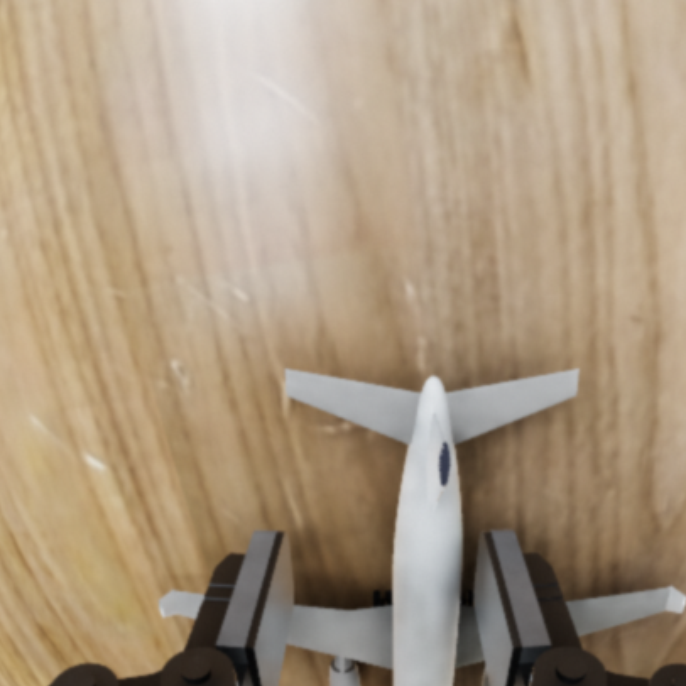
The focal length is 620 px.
Pixel 210,602 is how far from the camera? Roughly 108 mm.
Pixel 367,283 is how far from the camera? Roughly 127 mm.
The white toy airplane at 424,522 is how far from the camera? Roughly 117 mm.
